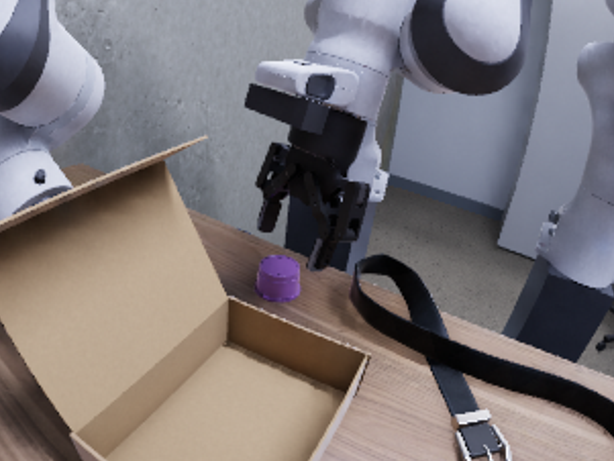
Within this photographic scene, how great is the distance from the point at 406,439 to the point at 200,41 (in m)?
1.033

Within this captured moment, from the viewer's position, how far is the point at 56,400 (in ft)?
0.704

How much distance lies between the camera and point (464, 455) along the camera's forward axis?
0.301m

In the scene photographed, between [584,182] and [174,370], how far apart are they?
2.164ft

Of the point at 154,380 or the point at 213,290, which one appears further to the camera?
the point at 213,290

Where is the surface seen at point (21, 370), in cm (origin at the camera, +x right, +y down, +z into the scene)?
(-27.5, 14.4, 31.1)

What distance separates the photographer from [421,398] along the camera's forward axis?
1.206 ft

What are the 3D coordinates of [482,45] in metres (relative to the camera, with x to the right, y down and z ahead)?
(0.132, -0.130, 0.255)

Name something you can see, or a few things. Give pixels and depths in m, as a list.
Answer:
- brown cardboard package [170, 417]: 0.310 m
- black belt [441, 357]: 0.401 m

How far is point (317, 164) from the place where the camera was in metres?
0.404

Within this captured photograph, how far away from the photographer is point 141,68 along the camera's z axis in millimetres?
849

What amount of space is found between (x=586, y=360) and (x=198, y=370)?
6.575 feet

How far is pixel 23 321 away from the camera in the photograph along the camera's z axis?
0.683 ft

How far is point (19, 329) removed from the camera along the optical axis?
205 millimetres

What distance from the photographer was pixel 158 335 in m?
0.300

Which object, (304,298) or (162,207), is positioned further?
(304,298)

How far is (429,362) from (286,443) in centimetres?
18.2

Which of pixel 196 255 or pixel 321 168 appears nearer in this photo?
pixel 196 255
